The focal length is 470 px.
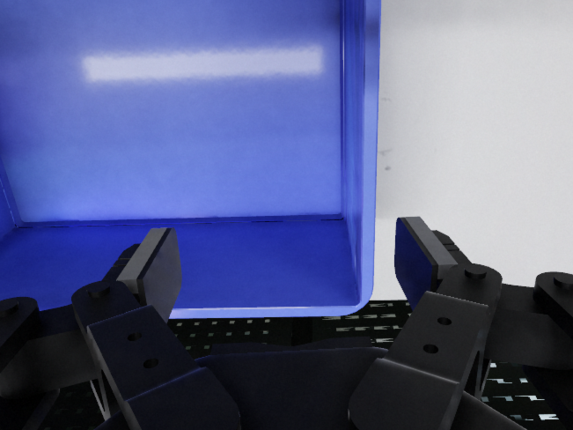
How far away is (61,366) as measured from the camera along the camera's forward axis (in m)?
0.106

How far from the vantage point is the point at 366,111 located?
0.315 metres

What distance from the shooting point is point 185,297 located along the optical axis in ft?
1.340

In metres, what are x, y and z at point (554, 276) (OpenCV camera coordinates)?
(0.060, 0.014, 0.104)

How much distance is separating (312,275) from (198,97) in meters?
0.218

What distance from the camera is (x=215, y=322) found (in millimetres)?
1567

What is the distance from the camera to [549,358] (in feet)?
0.344

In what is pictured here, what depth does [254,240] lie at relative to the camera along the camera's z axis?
49.6 cm

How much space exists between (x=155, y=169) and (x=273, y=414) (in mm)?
476

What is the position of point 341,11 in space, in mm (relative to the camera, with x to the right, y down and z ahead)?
(52, -193, 438)

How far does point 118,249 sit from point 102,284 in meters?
0.405

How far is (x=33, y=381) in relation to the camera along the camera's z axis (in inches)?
4.13

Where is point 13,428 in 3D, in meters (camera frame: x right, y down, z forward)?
(-0.056, 0.044, 0.098)

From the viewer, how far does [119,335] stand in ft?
0.277

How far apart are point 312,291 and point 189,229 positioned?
18.5cm

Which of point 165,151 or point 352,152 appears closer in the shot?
point 352,152

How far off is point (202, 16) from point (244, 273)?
250mm

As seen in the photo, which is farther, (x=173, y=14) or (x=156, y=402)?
(x=173, y=14)

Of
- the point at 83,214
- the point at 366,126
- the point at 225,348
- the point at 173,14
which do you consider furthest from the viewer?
the point at 83,214

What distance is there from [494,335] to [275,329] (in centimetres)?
88.1

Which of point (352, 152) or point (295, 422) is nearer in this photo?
point (295, 422)

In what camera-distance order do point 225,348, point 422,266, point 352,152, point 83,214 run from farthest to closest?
point 83,214
point 352,152
point 422,266
point 225,348

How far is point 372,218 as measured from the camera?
1.143ft
